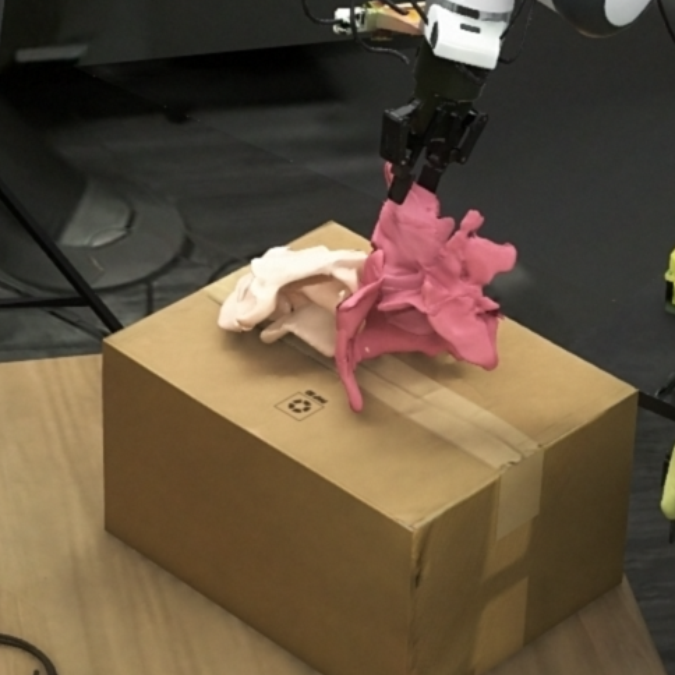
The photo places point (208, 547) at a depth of 4.38 meters.
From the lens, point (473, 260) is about 4.14 meters away.
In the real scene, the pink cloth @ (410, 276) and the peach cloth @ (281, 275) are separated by 0.18 meters, point to point.
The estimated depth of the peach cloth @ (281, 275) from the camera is 4.30 meters.
